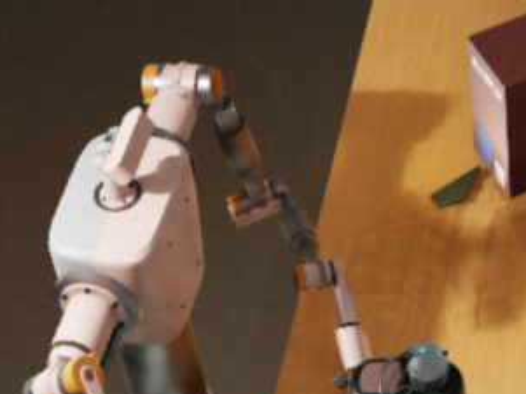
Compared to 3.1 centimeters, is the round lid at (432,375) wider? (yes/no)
yes

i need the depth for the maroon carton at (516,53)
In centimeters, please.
494 centimeters

